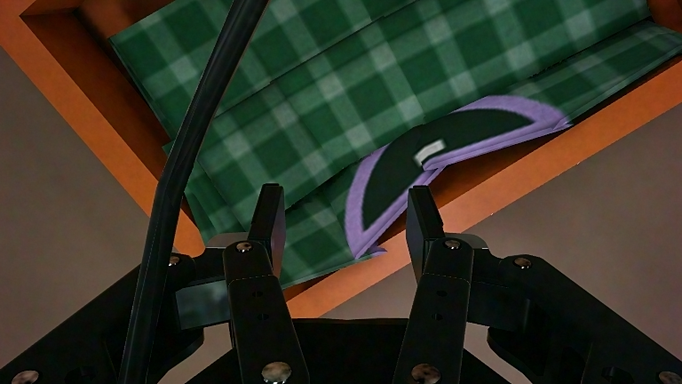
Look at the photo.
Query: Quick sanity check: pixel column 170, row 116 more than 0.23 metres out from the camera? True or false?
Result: true
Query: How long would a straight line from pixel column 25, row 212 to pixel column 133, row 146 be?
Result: My estimate is 0.156 metres.
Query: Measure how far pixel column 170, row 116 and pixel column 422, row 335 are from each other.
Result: Close to 0.291 metres.
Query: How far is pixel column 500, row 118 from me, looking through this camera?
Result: Estimated at 0.350 metres.
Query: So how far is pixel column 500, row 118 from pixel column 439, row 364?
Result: It's about 0.271 metres.
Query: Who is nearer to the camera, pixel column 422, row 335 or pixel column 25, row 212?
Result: Pixel column 422, row 335, I think.
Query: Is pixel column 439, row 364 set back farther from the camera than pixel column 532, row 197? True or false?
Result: false
